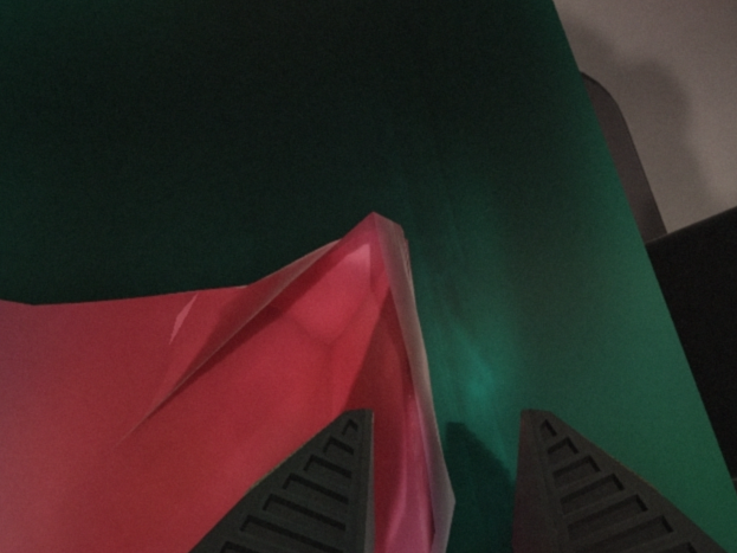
1. Who's closer to the camera, pixel column 697, row 425 or pixel column 241, row 180?
Pixel column 241, row 180
2. How far off is pixel column 335, row 392 from pixel column 249, row 128? Roughly is fine.
7 centimetres
3. How far is pixel column 517, row 246 located from pixel column 322, row 515? Roughly is fine.
14 centimetres
4. Please tell me the depth of pixel column 517, row 246 as seen from the camera. Roughly is fine.
25 centimetres
